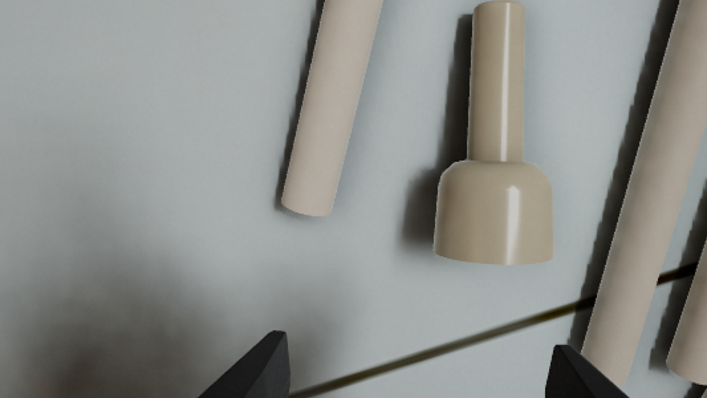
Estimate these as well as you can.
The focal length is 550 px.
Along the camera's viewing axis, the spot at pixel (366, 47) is 181 mm out.
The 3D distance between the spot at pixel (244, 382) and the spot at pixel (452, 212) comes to 106 mm.
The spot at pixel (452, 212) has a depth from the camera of 178 mm.
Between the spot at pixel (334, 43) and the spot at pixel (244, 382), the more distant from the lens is the spot at pixel (334, 43).
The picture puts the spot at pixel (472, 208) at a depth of 172 mm.
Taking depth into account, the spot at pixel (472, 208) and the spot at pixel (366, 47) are 64 mm apart.
